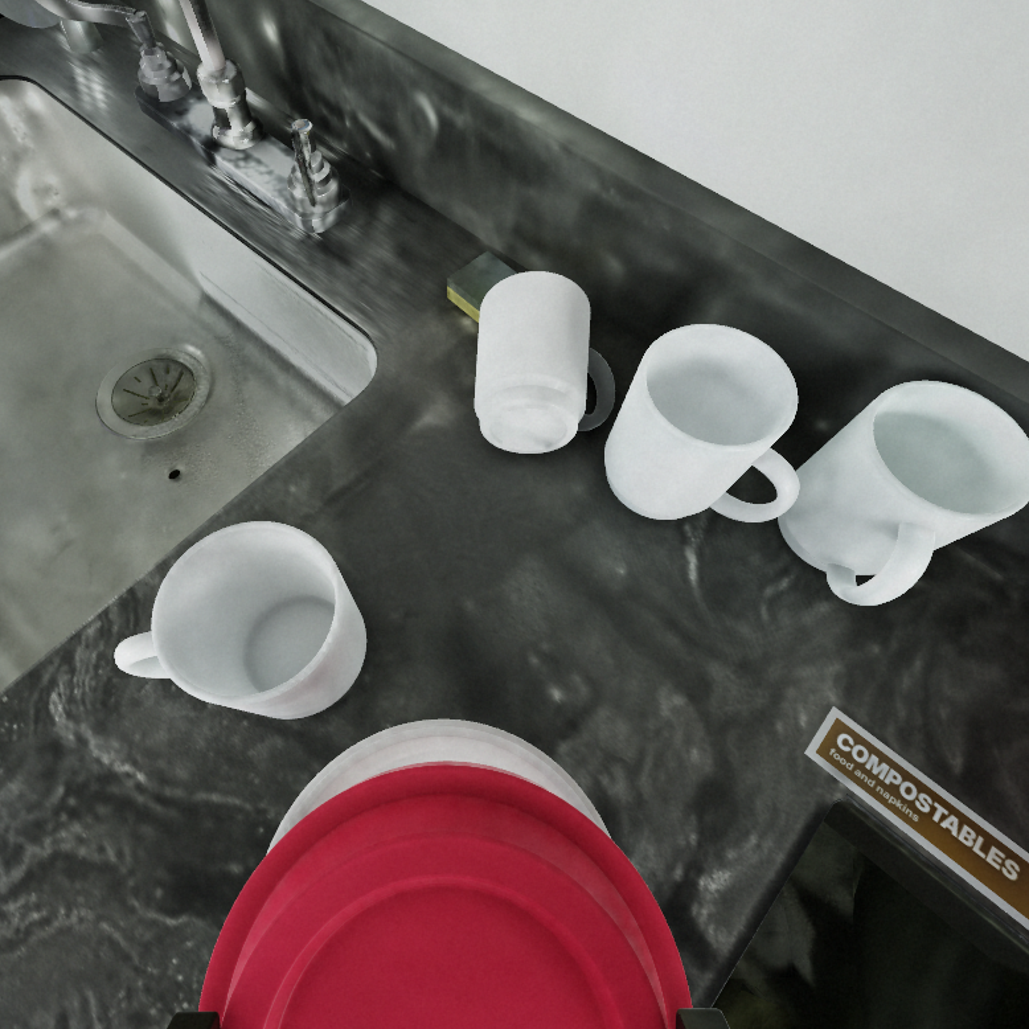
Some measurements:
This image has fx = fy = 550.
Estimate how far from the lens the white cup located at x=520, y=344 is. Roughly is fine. 0.31 meters
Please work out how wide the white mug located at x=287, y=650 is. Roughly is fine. 0.10 meters
